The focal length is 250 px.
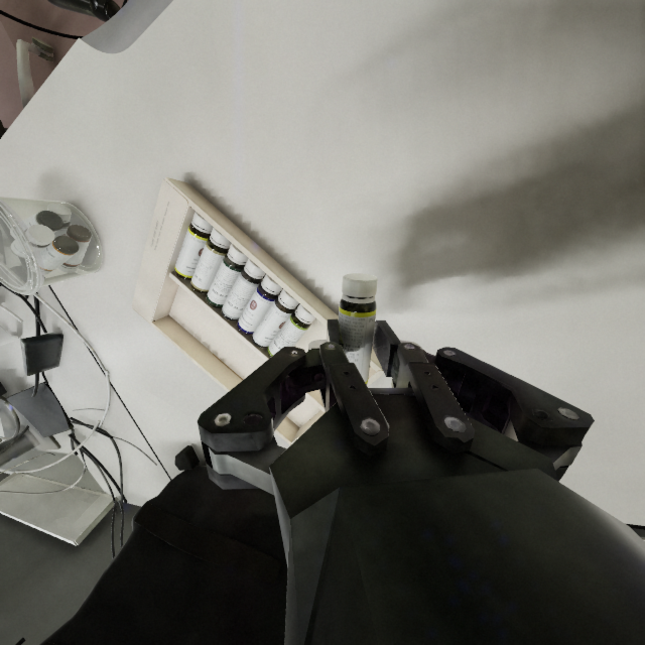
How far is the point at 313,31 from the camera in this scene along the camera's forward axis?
188mm

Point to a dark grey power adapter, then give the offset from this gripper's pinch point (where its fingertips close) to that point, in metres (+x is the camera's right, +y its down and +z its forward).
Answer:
(40,406), offset (-0.727, 0.204, 0.462)

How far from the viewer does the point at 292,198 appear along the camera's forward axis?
9.41 inches

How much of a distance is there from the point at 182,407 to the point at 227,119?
0.419 metres

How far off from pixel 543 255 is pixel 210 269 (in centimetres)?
29.9

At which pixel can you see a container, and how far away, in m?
(55, 243), 0.305 m

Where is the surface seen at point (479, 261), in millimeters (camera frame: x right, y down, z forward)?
(127, -50, 207)

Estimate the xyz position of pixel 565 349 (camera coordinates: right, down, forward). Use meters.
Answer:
(0.200, 0.022, 0.210)

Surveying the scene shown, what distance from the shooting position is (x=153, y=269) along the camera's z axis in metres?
0.297

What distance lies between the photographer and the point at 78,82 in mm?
270

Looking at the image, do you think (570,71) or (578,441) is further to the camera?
(570,71)

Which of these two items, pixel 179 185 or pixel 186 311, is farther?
pixel 186 311

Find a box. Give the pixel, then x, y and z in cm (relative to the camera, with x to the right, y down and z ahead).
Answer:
(226, 360), at (-13.3, 5.2, 35.2)

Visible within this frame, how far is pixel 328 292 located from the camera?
263 millimetres

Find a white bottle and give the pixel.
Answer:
(236, 297)

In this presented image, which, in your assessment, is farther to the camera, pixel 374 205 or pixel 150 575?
pixel 150 575

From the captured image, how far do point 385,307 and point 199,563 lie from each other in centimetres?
40.3

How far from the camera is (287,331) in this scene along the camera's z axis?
0.876 feet

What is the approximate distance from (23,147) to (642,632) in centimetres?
58.5

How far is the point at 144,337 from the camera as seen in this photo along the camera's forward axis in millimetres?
399

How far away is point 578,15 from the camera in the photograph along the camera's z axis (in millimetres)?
145
